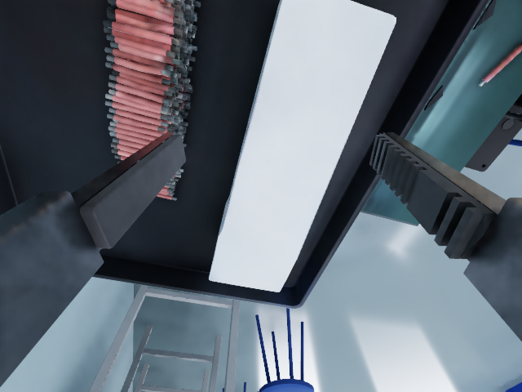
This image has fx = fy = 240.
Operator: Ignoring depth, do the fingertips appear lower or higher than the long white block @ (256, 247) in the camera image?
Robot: higher
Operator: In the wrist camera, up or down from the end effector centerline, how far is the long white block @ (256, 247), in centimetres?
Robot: down 11.1
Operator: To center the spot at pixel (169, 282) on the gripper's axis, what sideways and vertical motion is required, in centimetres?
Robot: left 11.9, down 19.8
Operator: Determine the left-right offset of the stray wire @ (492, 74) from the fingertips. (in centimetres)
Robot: right 19.8
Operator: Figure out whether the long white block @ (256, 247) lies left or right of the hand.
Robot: left
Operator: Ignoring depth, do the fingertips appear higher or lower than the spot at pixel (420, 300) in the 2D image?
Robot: higher
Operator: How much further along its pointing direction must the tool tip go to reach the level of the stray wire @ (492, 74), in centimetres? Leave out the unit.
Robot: 16.3
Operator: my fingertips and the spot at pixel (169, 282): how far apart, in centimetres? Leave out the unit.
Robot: 24.8
